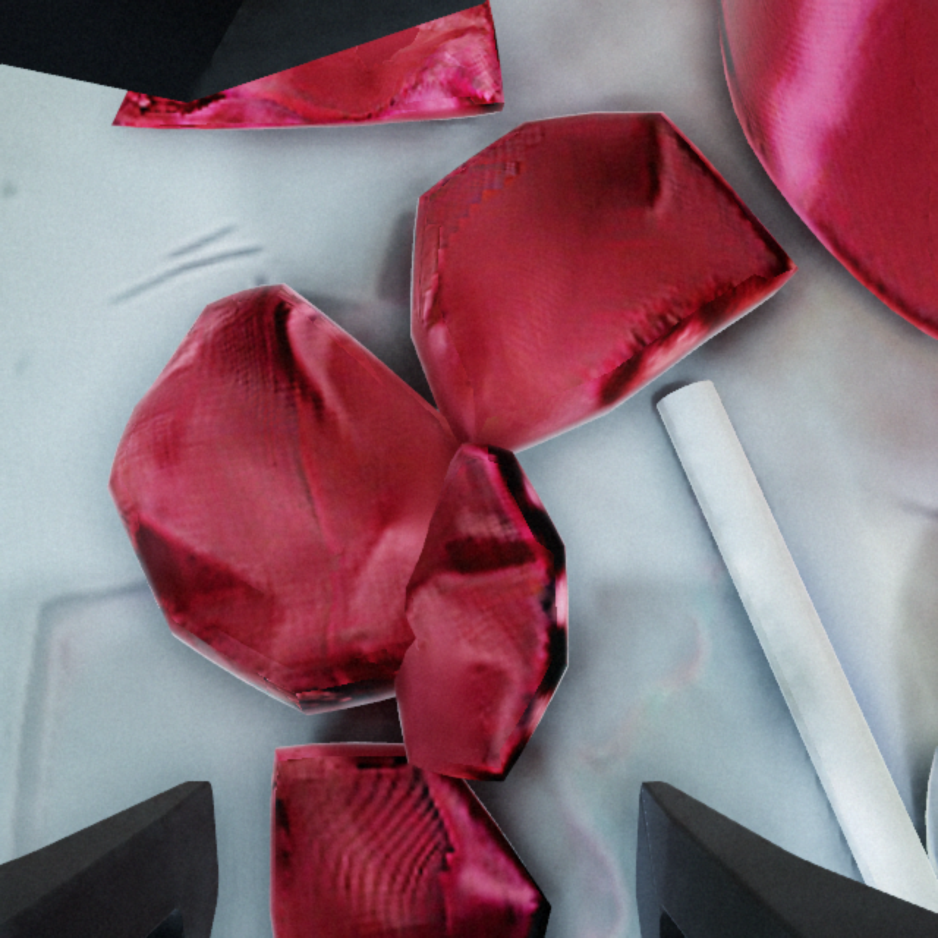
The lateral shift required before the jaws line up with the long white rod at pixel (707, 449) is 3 centimeters to the right.
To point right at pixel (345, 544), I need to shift 1 centimeter to the left and 3 centimeters up.
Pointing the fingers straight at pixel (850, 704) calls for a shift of 5 centimeters to the right and 1 centimeter up.
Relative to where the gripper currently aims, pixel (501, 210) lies 1 centimeter to the right and 6 centimeters up.
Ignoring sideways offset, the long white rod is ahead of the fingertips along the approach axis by 3 centimeters.
